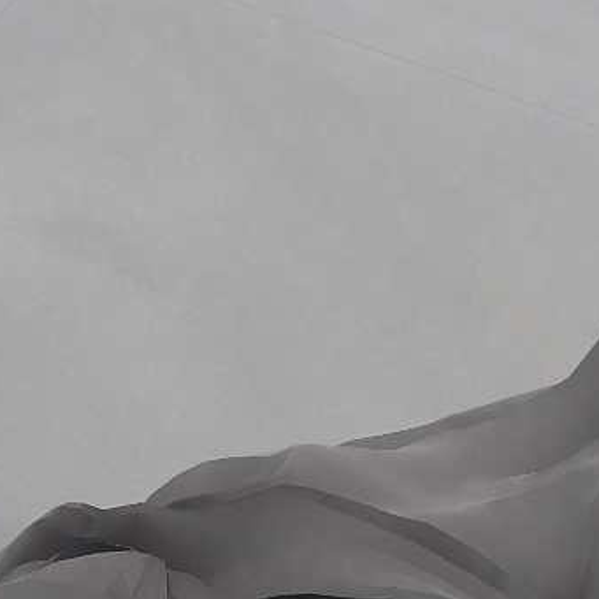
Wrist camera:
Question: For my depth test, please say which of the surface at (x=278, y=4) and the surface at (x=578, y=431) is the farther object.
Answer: the surface at (x=278, y=4)

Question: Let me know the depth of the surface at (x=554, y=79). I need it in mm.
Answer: roughly 836 mm

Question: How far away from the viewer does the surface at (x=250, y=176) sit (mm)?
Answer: roughly 801 mm

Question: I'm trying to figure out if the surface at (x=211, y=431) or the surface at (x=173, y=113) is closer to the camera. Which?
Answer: the surface at (x=211, y=431)

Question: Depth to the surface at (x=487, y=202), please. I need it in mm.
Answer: roughly 788 mm

